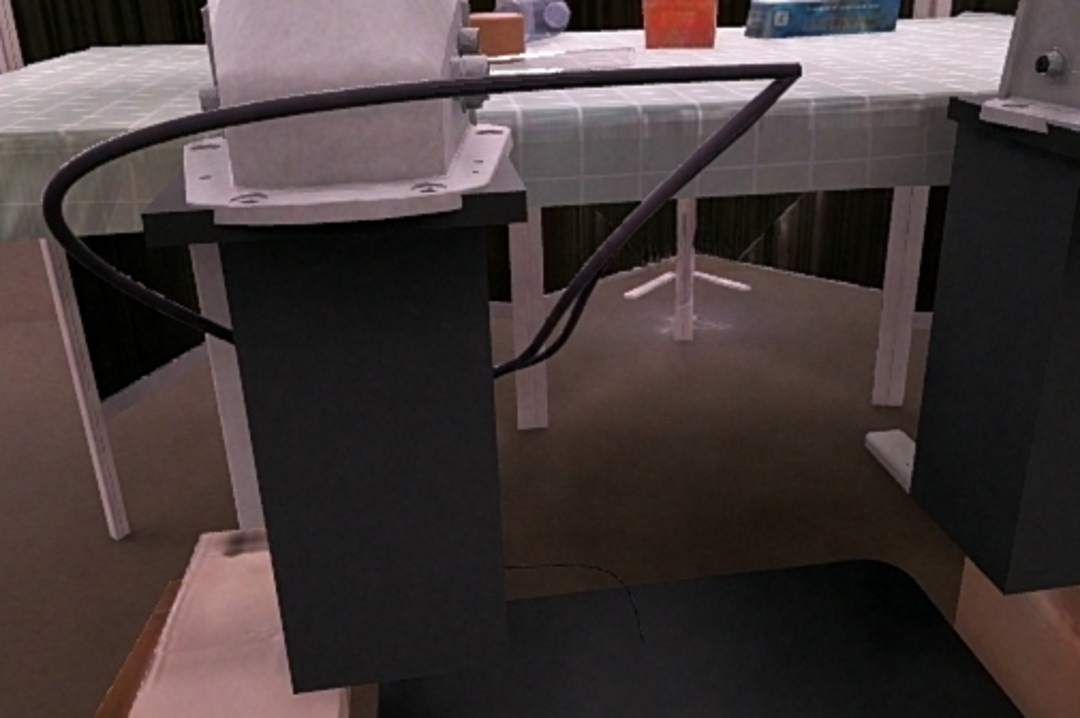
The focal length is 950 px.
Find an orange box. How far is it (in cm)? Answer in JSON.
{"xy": [689, 30], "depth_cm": 113.7}
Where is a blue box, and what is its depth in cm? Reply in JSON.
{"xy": [792, 26], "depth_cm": 124.0}
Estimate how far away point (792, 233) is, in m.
1.88
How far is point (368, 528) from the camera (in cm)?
57.9
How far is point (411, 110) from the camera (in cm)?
44.0
